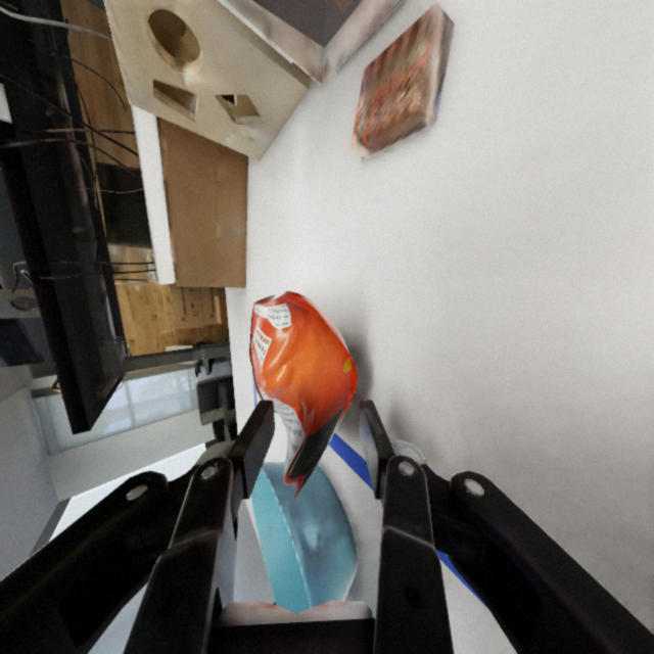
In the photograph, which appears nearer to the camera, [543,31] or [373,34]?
[543,31]

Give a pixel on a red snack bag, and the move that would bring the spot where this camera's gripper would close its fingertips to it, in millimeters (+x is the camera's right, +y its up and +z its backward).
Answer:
[321, 376], offset (2, 16, -18)

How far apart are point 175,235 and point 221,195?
10.3cm

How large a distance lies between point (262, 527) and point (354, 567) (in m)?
0.151

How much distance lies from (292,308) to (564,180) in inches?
5.10

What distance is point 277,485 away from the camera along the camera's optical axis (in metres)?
0.194

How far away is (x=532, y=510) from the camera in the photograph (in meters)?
0.090

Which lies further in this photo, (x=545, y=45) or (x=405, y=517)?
(x=545, y=45)

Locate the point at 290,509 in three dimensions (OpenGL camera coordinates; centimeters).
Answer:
(-3.4, -17.2, -17.9)

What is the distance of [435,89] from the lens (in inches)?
3.87

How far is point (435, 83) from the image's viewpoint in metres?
0.097

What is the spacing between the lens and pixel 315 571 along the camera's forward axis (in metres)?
0.157

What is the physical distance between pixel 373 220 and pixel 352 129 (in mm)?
77

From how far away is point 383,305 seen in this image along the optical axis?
0.143 meters

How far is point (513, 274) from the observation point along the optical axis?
0.285 feet

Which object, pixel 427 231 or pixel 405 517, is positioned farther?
pixel 427 231

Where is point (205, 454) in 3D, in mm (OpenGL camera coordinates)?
(-48, -50, -75)

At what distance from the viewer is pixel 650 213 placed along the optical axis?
61 mm
